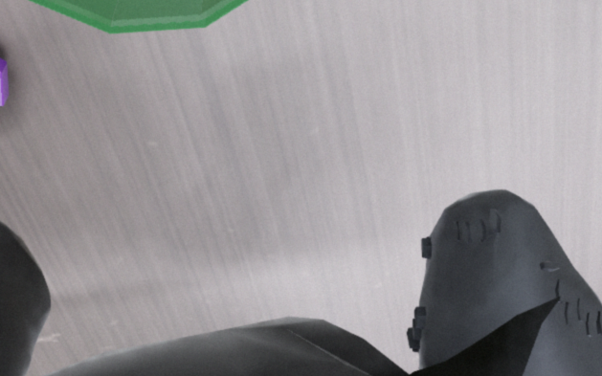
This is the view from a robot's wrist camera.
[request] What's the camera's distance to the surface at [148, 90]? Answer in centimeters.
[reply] Approximately 18.2 centimeters.
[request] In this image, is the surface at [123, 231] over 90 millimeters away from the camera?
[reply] Yes.
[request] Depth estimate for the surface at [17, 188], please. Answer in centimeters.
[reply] Approximately 19.8 centimeters.
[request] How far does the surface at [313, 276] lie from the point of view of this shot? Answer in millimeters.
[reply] Approximately 223 millimeters.
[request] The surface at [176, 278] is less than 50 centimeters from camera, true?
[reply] Yes.
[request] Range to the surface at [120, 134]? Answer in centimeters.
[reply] Approximately 18.9 centimeters.
